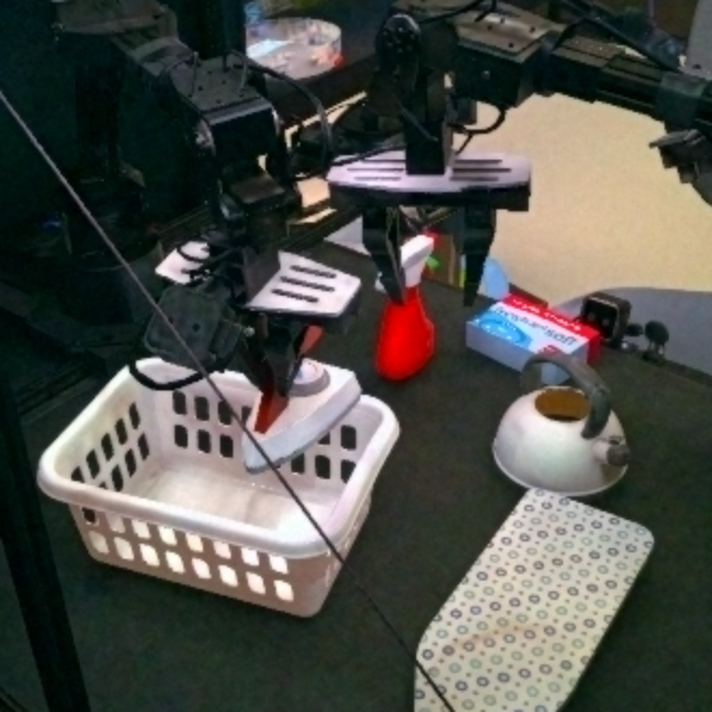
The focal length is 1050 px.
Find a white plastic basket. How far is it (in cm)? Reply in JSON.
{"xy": [173, 516], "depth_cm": 82.1}
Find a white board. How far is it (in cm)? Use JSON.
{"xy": [579, 590], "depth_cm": 82.7}
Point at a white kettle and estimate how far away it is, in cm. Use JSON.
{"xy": [581, 456], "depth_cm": 94.4}
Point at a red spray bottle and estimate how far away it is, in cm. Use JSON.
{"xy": [406, 329], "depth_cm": 112.1}
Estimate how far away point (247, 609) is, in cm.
88.2
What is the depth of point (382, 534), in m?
0.947
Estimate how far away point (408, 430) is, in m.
1.073
